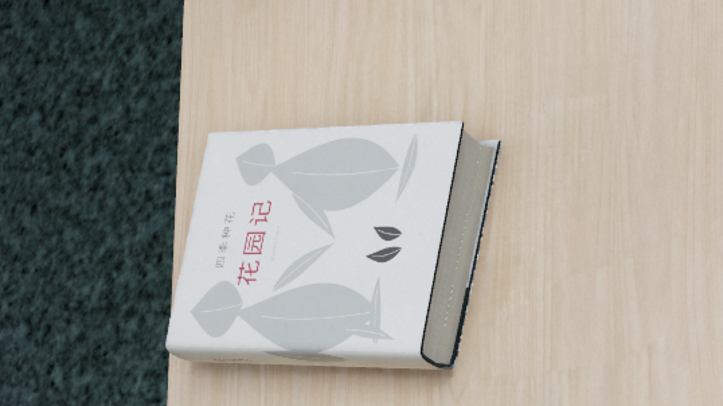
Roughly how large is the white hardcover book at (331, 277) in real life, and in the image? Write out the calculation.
True span ≈ 15.4 cm
Edge pixels: (329, 365), (337, 126)
Span in the image = sqrt((337 - 329)^2 + (365 - 126)^2) = 239 px
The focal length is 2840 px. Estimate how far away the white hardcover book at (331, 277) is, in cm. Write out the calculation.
Distance from the camera = focal length * true span / span in the image = 2840 * 15.4 / 239 = 183.0 cm
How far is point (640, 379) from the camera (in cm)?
162.3
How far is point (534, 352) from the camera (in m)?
1.680
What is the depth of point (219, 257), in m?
1.826
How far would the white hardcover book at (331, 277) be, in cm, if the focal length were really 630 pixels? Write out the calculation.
Distance from the camera = focal length * true span / span in the image = 630 * 15.4 / 239 = 40.6 cm
